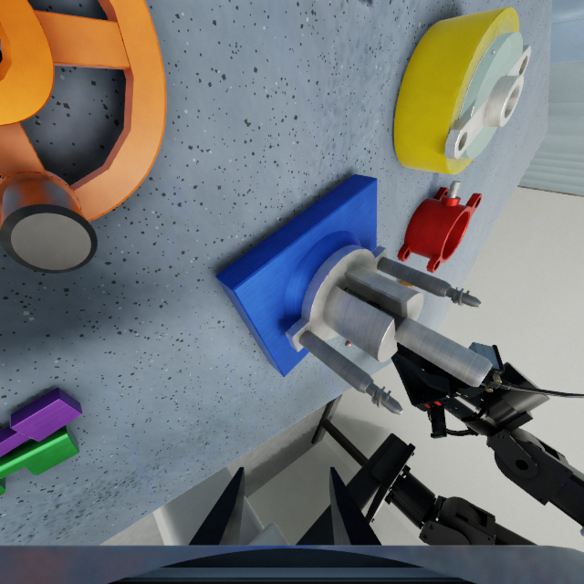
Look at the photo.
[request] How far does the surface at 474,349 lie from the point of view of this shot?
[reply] 34.7cm
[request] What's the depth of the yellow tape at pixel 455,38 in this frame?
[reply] 17.7cm
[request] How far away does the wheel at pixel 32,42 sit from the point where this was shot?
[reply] 6.3cm
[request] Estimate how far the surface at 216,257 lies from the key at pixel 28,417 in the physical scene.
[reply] 11.7cm
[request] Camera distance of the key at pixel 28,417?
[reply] 11.9cm
